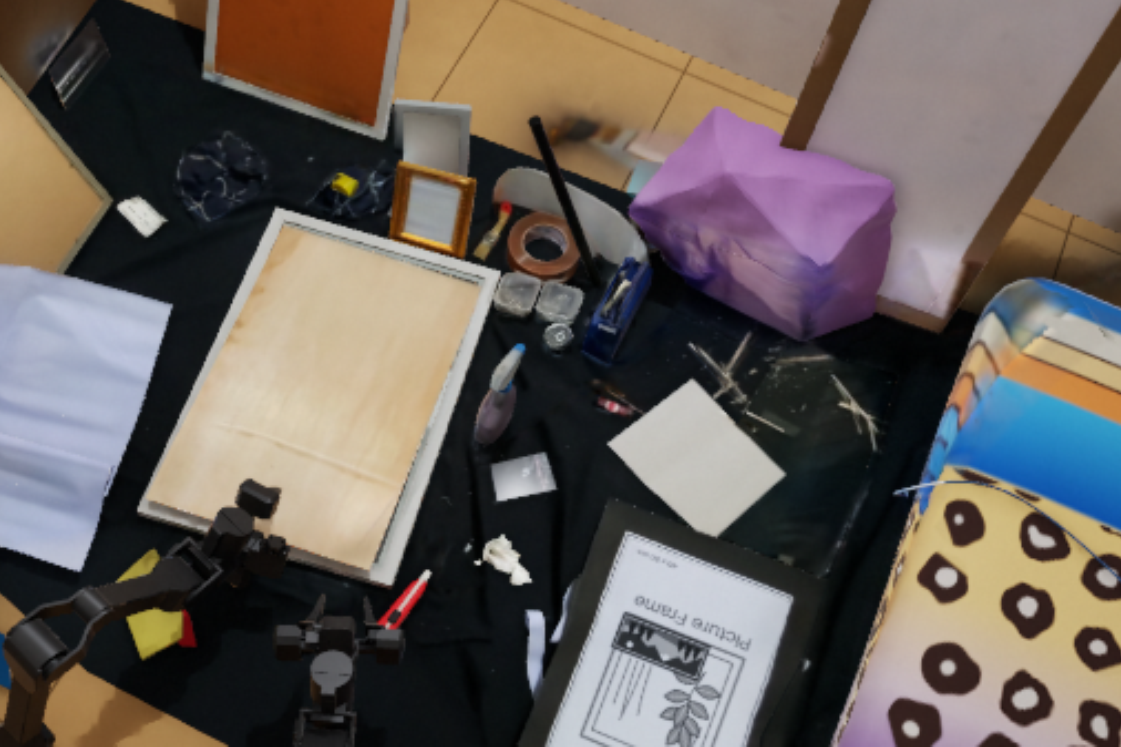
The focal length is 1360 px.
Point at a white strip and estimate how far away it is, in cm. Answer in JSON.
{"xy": [537, 663], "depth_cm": 219.2}
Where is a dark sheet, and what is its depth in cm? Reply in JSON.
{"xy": [805, 495], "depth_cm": 238.6}
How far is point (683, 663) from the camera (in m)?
2.222
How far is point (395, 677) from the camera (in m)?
2.160
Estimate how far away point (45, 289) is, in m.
2.302
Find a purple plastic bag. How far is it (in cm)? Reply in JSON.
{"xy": [754, 196], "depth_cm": 227.2}
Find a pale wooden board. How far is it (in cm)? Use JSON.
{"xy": [320, 315], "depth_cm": 242.0}
